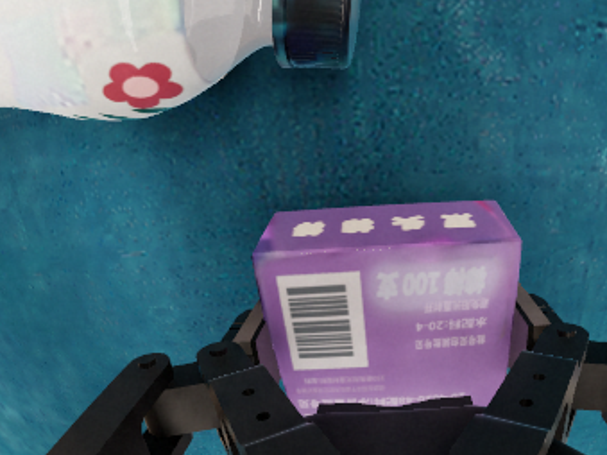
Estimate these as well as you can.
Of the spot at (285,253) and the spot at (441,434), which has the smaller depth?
the spot at (441,434)
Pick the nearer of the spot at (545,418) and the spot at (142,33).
the spot at (545,418)
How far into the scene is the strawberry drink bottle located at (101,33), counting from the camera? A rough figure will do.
about 10 cm
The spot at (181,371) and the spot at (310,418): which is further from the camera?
the spot at (181,371)
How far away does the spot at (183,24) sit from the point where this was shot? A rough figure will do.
about 10 cm
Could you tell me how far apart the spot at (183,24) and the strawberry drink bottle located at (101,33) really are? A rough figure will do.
about 2 cm
